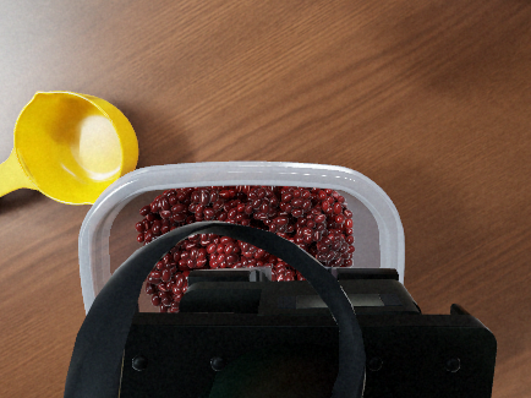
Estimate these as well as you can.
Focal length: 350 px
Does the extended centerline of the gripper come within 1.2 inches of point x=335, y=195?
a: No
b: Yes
a

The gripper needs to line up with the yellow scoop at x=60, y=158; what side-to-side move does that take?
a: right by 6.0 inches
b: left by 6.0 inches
b

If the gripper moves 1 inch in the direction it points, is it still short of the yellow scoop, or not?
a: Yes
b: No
a

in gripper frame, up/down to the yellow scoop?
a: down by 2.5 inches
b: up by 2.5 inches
b

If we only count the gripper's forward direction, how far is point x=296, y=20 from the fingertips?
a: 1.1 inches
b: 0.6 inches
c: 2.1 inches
c

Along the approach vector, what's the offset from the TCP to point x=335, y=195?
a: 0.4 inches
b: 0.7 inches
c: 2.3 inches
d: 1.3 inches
d

